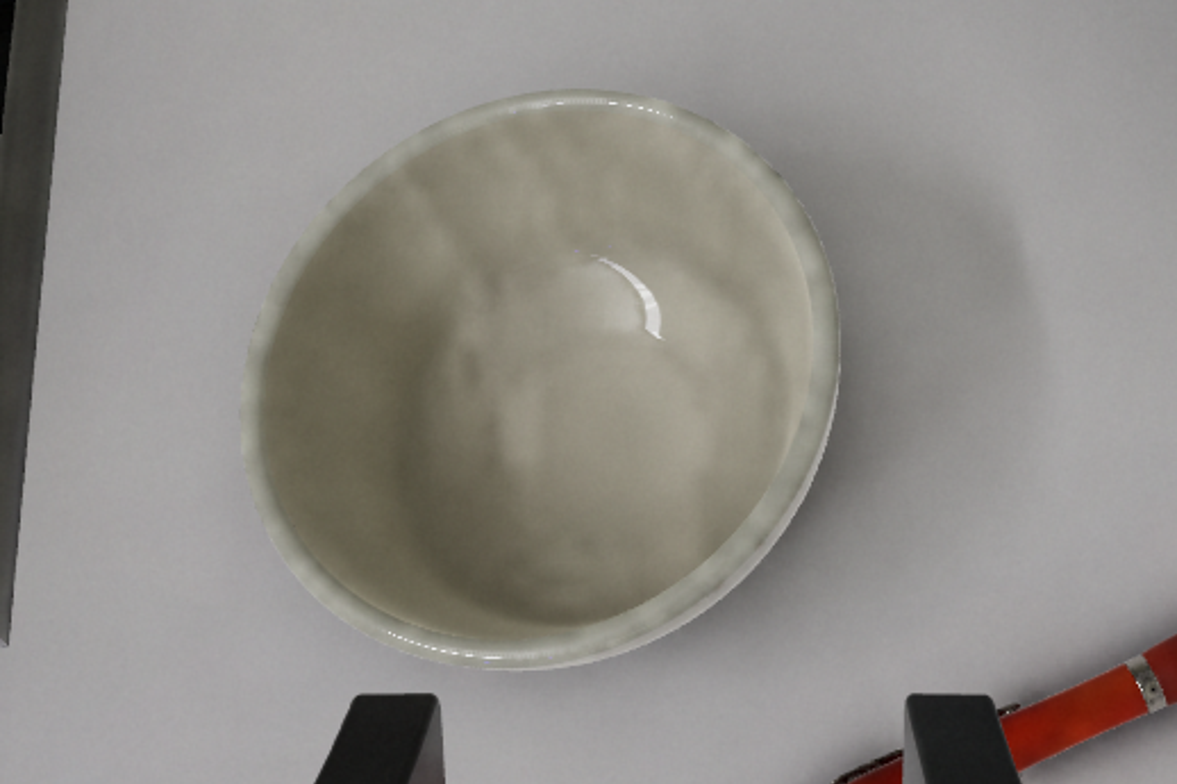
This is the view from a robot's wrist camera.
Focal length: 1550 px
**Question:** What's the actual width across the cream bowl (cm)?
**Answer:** Close to 13.0 cm.

